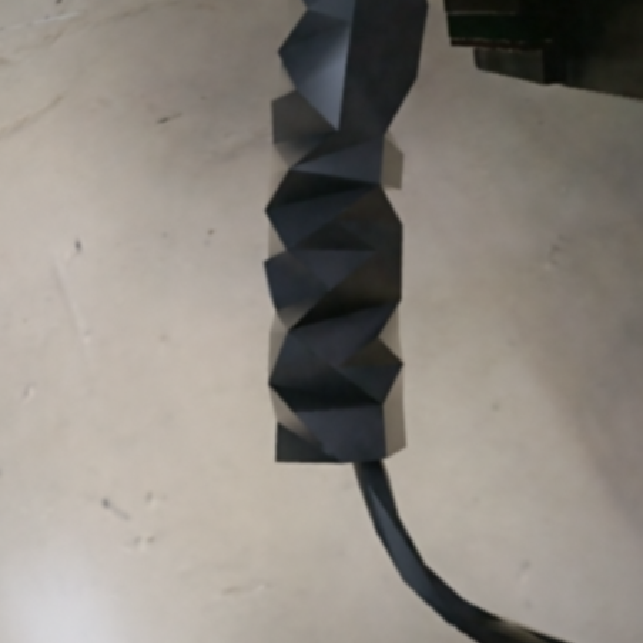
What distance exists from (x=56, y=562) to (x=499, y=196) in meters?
0.15

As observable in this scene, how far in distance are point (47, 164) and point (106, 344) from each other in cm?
7.0

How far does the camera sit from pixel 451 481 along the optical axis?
5.21 inches

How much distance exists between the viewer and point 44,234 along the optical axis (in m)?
0.17

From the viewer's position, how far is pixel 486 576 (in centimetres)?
12.3

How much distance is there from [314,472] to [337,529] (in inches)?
0.54

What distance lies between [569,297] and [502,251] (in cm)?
2.1

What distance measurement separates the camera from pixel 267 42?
0.644ft

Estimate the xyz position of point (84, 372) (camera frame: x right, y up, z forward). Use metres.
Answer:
(-0.060, -0.011, 0.150)

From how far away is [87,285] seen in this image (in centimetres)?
16.1

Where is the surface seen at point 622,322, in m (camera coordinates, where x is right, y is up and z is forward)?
(0.075, 0.002, 0.146)

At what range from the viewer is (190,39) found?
200mm

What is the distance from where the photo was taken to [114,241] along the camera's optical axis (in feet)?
0.55

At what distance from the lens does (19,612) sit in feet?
0.41

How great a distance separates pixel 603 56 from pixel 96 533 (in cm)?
14.2

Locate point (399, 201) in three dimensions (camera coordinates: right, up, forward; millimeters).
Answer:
(20, 32, 164)

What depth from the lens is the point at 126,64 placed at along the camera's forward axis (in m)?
0.20
